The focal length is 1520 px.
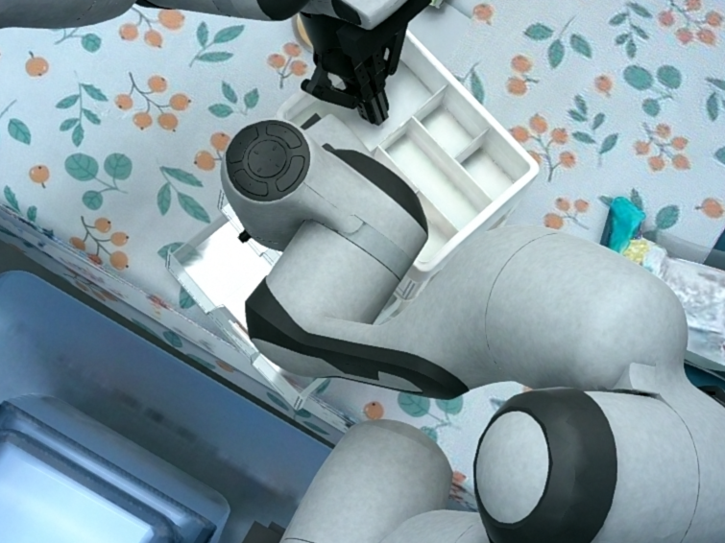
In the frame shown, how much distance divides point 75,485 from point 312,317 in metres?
0.422

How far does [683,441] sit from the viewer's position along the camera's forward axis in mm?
919

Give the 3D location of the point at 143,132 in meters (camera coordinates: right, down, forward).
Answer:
(-0.240, -0.152, 1.661)

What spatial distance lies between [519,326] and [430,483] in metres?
0.244

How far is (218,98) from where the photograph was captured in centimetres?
168.8

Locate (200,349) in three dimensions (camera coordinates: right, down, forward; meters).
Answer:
(-0.176, 0.085, 1.651)

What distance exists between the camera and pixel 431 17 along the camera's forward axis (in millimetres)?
1762

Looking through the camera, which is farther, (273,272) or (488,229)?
(488,229)

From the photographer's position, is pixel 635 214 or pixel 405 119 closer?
pixel 405 119

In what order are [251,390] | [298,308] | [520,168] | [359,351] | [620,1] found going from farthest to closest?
[620,1] → [251,390] → [520,168] → [298,308] → [359,351]

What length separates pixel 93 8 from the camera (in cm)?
101.5

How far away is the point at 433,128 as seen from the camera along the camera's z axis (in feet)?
4.938

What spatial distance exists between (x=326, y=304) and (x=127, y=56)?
58.9 cm

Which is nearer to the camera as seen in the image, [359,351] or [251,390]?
[359,351]

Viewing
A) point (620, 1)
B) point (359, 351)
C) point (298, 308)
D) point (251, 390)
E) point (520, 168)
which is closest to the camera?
point (359, 351)

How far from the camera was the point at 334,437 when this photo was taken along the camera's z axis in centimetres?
166.9

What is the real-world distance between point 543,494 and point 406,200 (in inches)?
16.34

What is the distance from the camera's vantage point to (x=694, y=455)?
91.9 centimetres

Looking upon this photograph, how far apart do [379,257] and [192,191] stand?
46.9 centimetres

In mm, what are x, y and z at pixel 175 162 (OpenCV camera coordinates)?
(-204, -119, 1656)

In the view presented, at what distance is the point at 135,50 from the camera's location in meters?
1.692

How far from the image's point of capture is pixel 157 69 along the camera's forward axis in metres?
1.688

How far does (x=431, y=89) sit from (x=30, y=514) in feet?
1.888
